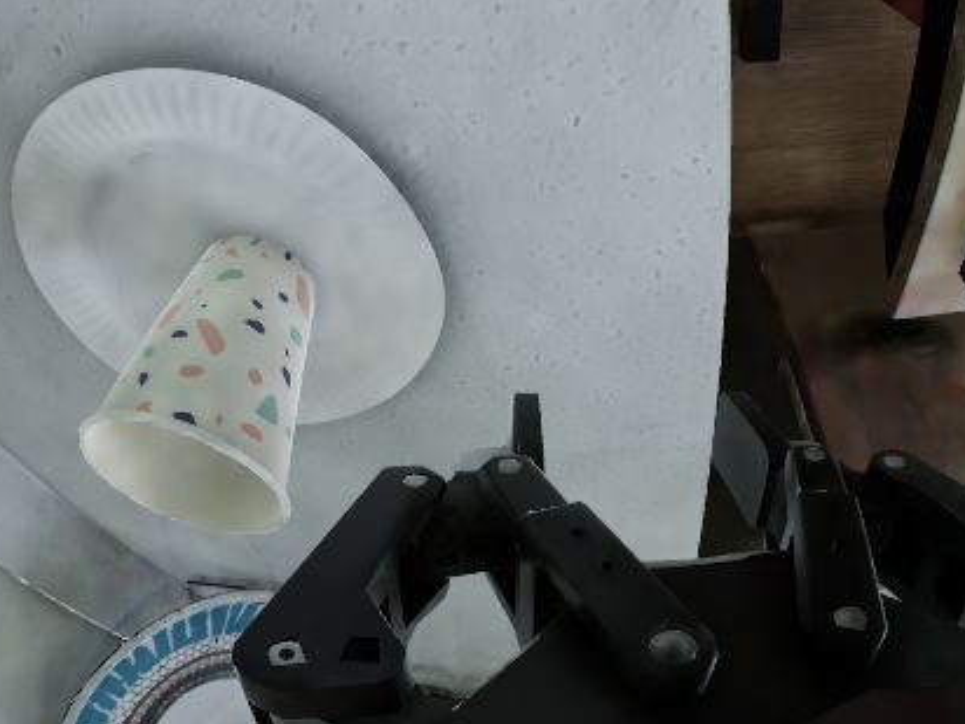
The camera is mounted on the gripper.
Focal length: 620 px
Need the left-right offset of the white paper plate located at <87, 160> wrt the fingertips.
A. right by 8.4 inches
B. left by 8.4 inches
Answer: B
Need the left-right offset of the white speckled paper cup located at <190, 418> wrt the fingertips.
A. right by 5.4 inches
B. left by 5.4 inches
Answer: B
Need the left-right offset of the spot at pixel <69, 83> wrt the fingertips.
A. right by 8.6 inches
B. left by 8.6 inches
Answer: B
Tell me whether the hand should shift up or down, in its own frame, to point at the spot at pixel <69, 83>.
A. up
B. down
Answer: A
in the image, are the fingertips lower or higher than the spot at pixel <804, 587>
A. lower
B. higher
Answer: B
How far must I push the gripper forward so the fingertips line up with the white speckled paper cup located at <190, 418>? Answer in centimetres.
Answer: 1.6 centimetres.
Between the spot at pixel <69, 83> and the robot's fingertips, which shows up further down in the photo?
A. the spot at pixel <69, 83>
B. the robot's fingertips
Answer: B
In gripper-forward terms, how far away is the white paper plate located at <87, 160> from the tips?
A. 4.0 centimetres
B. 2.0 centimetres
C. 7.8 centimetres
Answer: C
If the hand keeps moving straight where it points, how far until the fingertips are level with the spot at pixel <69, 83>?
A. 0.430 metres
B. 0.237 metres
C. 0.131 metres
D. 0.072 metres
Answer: D
